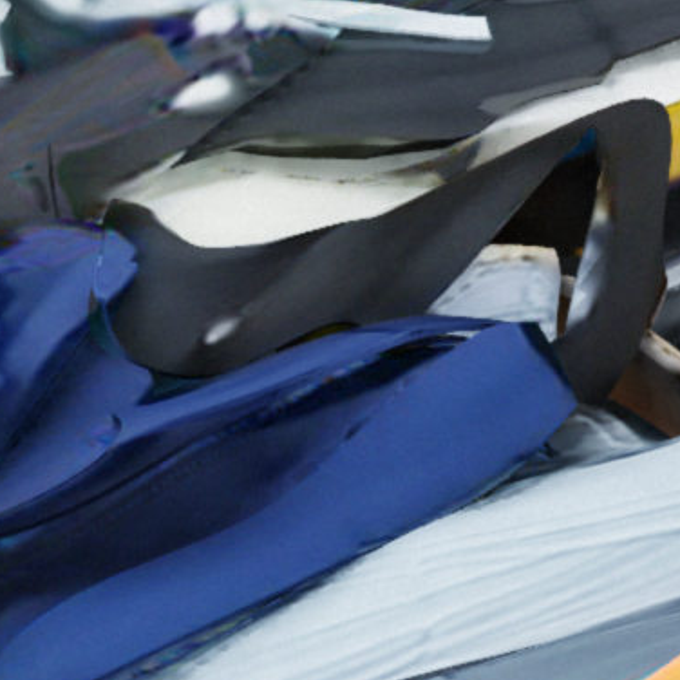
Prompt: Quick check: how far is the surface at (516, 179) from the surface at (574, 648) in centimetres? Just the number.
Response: 17.0

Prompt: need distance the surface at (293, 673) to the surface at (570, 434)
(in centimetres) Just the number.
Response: 13.0

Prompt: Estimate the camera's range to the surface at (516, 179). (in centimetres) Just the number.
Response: 81.3

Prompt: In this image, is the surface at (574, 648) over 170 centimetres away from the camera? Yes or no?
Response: No

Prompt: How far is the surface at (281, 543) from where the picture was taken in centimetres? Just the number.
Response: 72.5

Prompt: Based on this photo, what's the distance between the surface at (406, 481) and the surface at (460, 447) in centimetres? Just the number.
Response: 2.0

